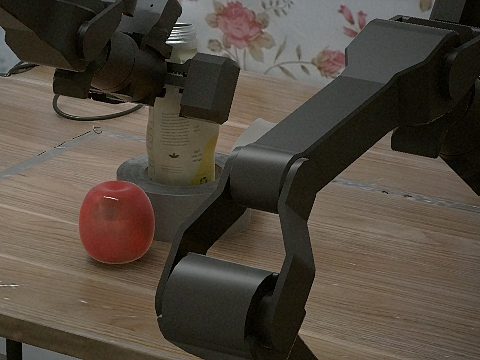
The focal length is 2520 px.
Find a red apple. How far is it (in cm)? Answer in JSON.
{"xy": [113, 223], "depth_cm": 235.8}
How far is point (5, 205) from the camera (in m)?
2.54
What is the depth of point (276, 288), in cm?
150.6
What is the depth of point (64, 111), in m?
2.82
